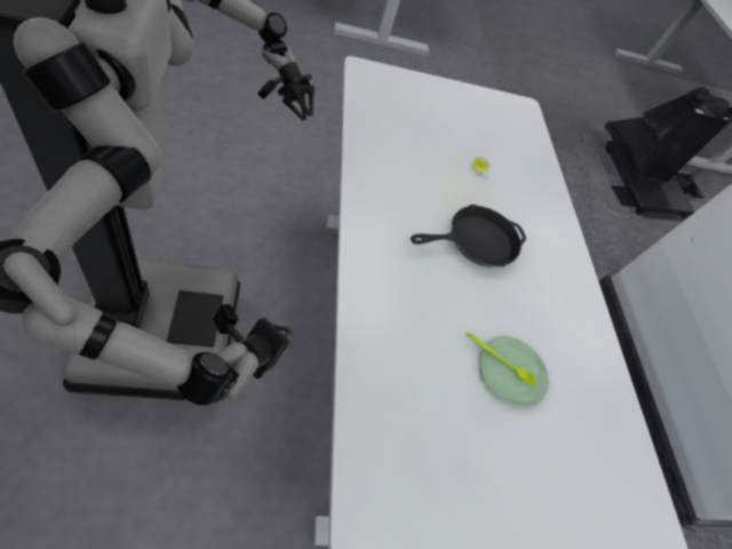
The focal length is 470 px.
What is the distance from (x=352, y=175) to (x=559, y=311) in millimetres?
713

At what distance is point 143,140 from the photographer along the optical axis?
758 millimetres

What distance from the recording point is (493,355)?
1183 millimetres

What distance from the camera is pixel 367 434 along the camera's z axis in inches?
39.36

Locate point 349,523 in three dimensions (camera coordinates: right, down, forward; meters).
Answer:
(-0.032, 0.473, 0.898)

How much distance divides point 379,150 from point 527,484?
102.5 centimetres

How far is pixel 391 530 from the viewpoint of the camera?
910 millimetres

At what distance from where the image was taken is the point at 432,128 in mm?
1637

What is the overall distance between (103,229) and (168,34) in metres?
0.51

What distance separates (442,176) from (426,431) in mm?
820

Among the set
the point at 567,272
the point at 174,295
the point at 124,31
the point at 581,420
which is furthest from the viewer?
the point at 174,295

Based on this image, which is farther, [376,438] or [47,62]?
[376,438]

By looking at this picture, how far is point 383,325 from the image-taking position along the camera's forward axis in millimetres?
1155

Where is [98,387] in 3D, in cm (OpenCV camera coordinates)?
(-85.2, 36.0, 150.5)

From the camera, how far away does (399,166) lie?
1488 millimetres

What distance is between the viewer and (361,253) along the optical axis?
126.0 cm

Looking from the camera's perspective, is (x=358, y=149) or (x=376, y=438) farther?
(x=358, y=149)
